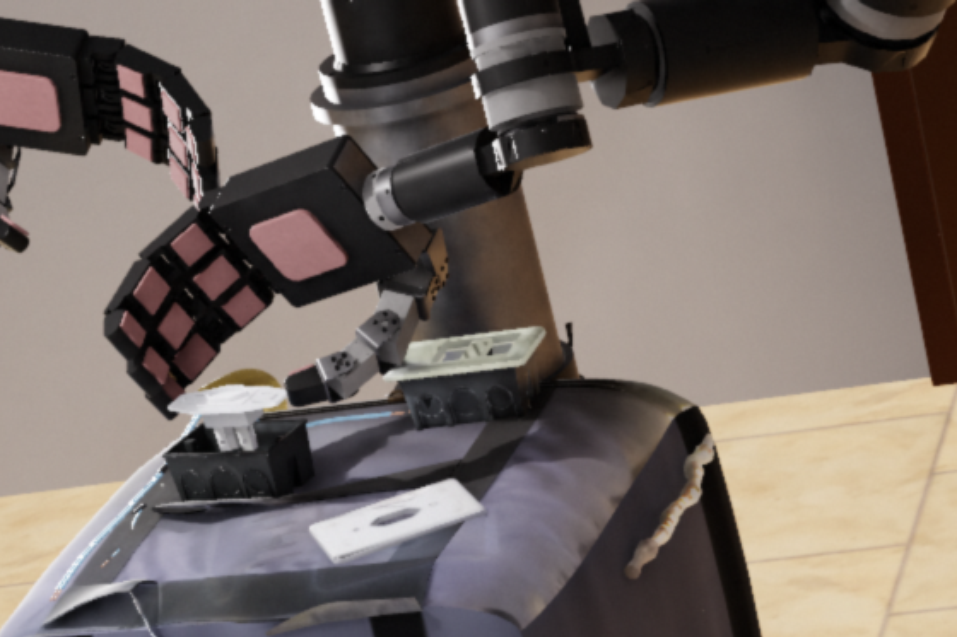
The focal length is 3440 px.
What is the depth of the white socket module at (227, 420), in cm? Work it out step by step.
Actual size ≈ 4.9 cm
Edge pixels: (227, 385), (227, 450)
Size in pixels = 450 - 385 = 65 px
Distance from the camera = focal length × actual size / size in pixels = 3440 × 4.9 / 65 = 259.3 cm
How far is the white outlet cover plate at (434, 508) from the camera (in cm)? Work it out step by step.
Actual size ≈ 11.9 cm
Edge pixels: (320, 546), (471, 494)
Size in pixels = √((471 - 320)² + (546 - 494)²) = 160 px
Distance from the camera = focal length × actual size / size in pixels = 3440 × 11.9 / 160 = 255.8 cm
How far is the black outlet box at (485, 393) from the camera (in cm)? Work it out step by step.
Actual size ≈ 10.5 cm
Edge pixels: (410, 409), (539, 382)
Size in pixels = √((539 - 410)² + (409 - 382)²) = 132 px
Distance from the camera = focal length × actual size / size in pixels = 3440 × 10.5 / 132 = 273.6 cm
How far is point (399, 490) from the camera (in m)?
2.609
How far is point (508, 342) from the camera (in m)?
2.719
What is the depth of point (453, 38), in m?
2.969
